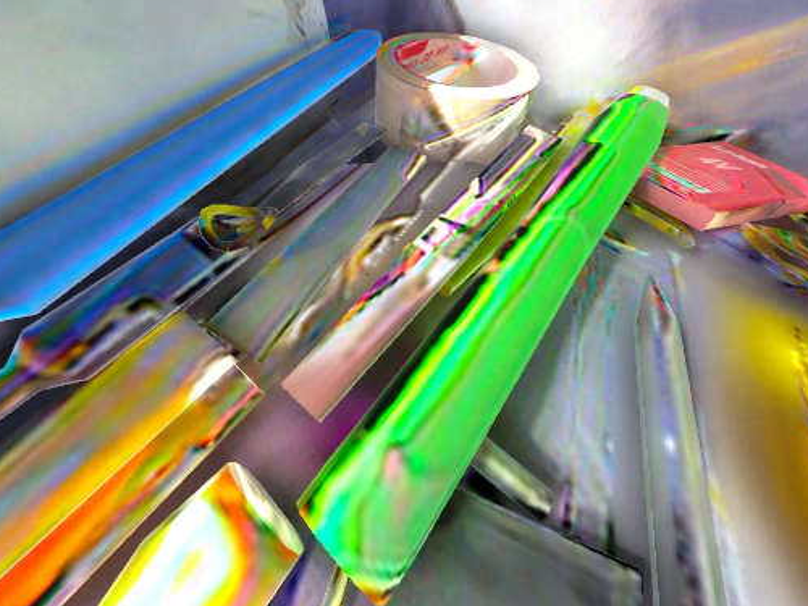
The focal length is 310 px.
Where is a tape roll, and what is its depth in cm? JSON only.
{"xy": [433, 110], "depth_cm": 8.6}
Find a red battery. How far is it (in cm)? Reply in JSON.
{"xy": [702, 199], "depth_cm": 7.3}
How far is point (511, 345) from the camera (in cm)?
4.4
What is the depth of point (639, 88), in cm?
9.7
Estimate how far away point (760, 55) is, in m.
0.090
